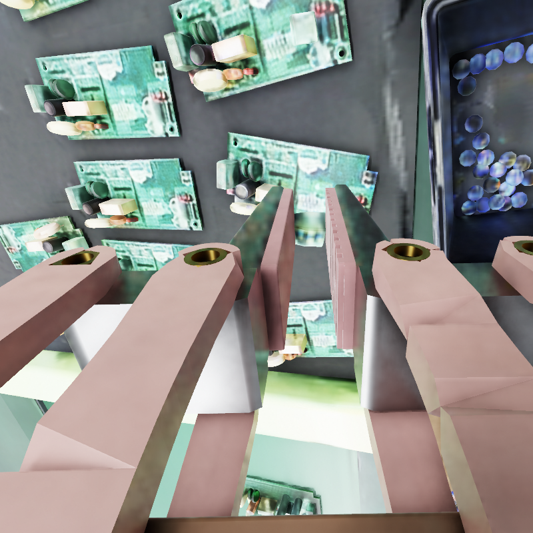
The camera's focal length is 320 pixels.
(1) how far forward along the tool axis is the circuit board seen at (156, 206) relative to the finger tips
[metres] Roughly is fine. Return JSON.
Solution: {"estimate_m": 0.11}
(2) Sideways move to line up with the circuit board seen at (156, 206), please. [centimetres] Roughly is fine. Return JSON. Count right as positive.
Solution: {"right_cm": -10}
